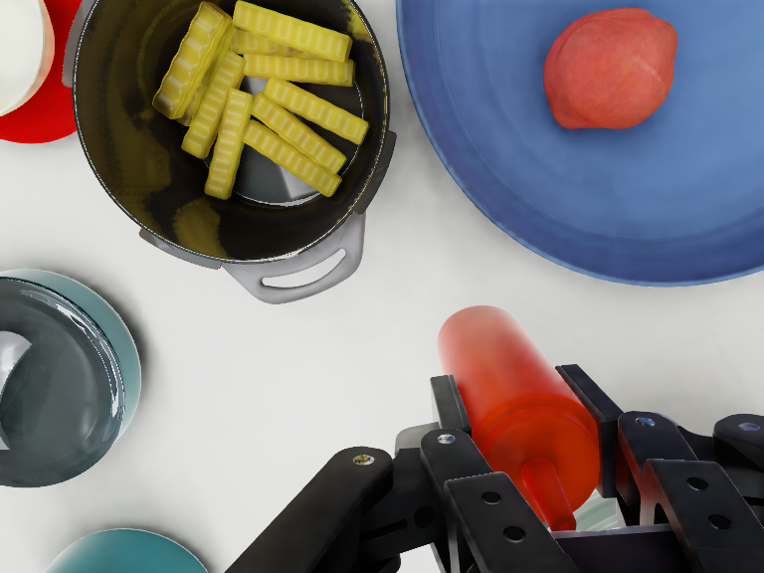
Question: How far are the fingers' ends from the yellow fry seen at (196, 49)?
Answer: That's about 18.9 cm.

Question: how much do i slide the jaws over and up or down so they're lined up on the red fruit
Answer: Roughly 6.1 cm to the right and 10.2 cm up.

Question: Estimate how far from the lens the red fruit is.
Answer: Maybe 21.5 cm.

